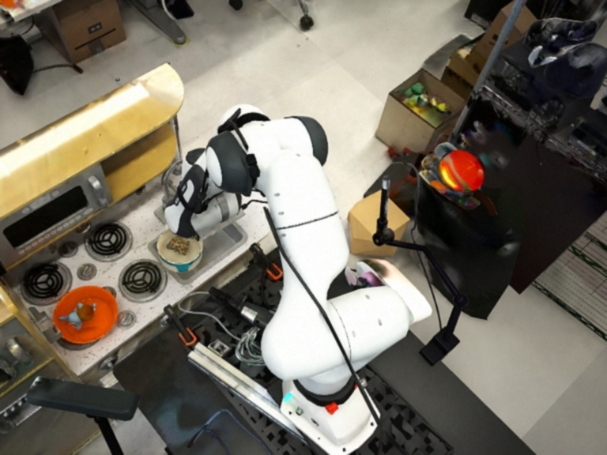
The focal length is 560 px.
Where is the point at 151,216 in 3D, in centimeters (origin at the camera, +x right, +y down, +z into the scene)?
(-46.0, -3.2, 170.9)

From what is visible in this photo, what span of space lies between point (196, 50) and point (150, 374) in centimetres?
203.8

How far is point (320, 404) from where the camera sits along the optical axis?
3.544 feet

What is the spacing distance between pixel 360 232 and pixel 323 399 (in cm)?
121.7

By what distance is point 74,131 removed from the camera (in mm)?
1322

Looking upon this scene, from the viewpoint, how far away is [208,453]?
120.1 centimetres

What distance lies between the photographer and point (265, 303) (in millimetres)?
1365

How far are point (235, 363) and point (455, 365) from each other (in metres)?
1.151

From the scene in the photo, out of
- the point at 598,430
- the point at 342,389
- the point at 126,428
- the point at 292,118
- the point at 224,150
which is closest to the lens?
the point at 224,150

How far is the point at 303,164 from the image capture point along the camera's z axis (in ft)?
2.867

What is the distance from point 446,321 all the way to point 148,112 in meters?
1.438

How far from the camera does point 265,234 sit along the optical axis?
1715mm

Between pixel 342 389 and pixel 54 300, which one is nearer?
pixel 342 389

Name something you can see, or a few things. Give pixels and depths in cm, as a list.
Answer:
- grey cable (251, 352): 128.3 cm
- plush toy (85, 316): 147.3 cm
- microwave door (52, 207): 130.6 cm

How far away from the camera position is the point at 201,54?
2872 millimetres

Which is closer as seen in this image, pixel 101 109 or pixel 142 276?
pixel 101 109

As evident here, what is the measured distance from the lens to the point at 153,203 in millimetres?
1734

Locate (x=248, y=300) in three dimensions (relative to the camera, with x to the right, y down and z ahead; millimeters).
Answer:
(-134, 178, 1378)
